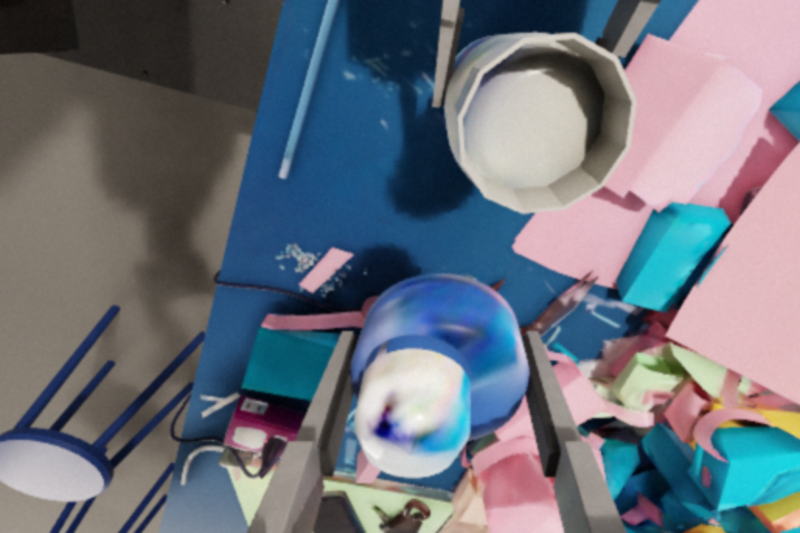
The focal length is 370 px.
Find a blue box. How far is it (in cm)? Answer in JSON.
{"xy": [277, 353], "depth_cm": 36.6}
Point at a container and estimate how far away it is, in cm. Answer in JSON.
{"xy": [533, 132], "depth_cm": 13.1}
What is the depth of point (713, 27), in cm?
27.4
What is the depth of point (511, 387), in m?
0.120
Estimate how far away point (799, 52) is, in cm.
28.3
